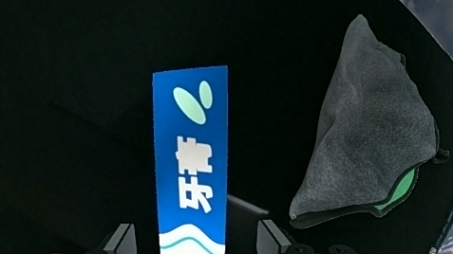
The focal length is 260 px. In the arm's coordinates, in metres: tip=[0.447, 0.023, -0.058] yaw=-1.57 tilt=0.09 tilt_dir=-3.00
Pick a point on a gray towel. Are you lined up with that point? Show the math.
Gray towel: at (376, 159)
Spot straight below the gripper: (194, 208)
Error right in the image ≈ 0.180 m
Error up in the image ≈ 0.029 m
Image right, in the arm's axes = (cos(yaw), sin(yaw)) = (cos(-1.57), sin(-1.57)) = (0.001, -1.000)
Image up, in the arm's axes = (-sin(yaw), cos(yaw)) = (1.000, 0.001)
Move = error right × image right + error up × image up = 0.180 × (0.001, -1.000) + 0.029 × (1.000, 0.001) = (0.029, -0.180) m
Target = tip + move = (0.447, 0.023) + (0.029, -0.180) = (0.476, -0.157) m
Length of the move = √(0.029² + (-0.180)²) = 0.182 m
Lined up (within 0.02 m)? 0.182 ≥ 0.02, so no
